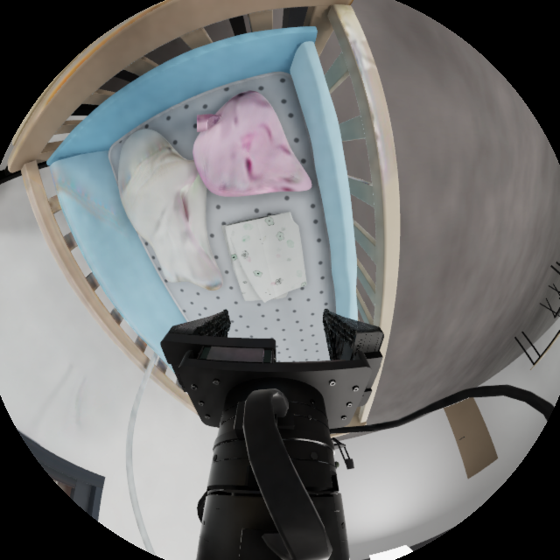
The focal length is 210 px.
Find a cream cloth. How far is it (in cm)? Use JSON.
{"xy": [180, 232], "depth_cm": 35.2}
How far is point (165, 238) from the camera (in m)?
0.350
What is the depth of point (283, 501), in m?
0.018
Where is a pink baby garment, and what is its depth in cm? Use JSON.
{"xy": [248, 130], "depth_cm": 26.0}
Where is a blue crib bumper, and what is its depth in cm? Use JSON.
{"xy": [119, 274], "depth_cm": 31.7}
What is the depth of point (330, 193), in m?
0.290
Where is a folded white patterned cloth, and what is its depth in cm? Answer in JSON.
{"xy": [251, 255], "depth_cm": 40.7}
